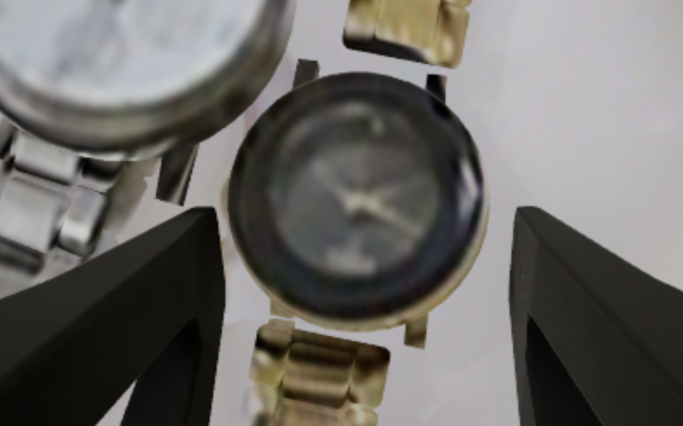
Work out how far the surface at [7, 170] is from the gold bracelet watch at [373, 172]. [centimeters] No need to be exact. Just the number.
4
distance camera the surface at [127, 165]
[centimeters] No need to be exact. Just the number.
12
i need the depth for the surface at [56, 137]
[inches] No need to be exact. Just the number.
4
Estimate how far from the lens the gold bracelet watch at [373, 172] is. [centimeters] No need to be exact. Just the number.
11
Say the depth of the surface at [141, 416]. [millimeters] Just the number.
97
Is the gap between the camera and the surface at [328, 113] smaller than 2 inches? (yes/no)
no
